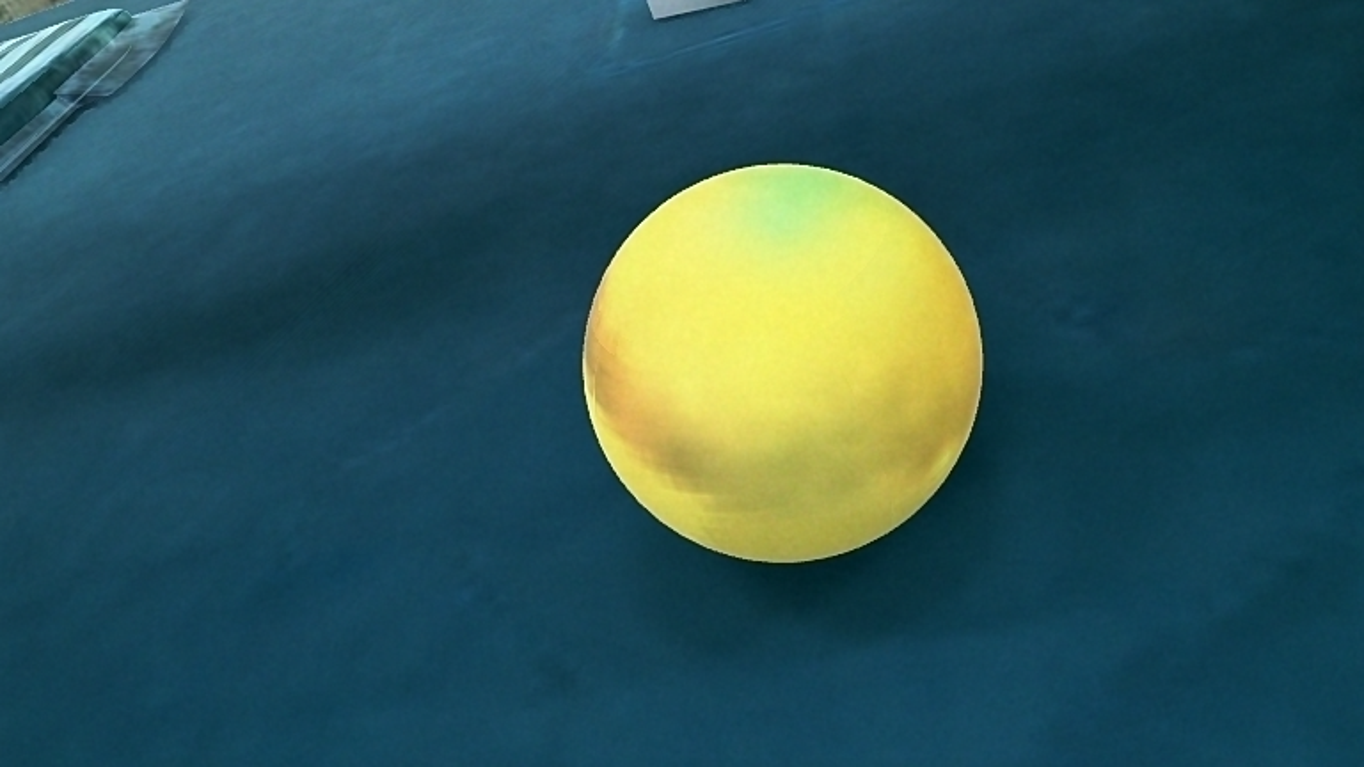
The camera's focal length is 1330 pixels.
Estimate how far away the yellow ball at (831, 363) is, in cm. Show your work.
Actual span ≈ 4.8 cm
Endpoints: (582, 363), (982, 363)
Apparent span = 982 - 582 = 400 px
Depth = focal length * actual span / apparent span = 1330 * 4.8 / 400 = 16.0 cm
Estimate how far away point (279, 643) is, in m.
0.202
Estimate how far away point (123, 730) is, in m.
0.198
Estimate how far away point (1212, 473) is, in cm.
16.6
